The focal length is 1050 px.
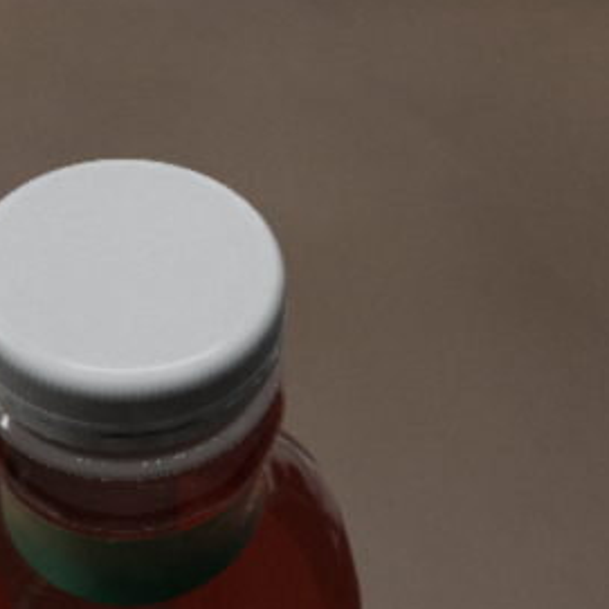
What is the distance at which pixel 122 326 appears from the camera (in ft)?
0.401

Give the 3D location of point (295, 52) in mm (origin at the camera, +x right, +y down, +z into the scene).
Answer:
(-4, -134, 564)

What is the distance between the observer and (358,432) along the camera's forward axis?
0.410 m

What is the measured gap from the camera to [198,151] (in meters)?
0.505

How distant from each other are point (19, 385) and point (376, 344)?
325 millimetres

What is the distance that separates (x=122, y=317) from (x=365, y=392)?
30.5cm

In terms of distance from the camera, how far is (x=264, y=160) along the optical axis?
0.506 m

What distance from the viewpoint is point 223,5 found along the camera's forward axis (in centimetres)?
58.4

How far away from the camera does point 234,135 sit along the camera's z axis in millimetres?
515

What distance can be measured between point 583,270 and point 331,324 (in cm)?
12.6

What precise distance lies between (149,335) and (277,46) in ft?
1.529

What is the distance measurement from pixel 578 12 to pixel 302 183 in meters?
0.235

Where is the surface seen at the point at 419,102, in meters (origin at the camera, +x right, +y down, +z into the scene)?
(0.060, -0.105, 0.549)

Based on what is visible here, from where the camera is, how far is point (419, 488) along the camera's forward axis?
0.396 metres

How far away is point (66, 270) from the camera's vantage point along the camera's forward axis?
127 mm

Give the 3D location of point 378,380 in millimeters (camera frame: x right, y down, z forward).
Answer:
(31, 31, 427)

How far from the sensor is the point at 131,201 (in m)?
0.136
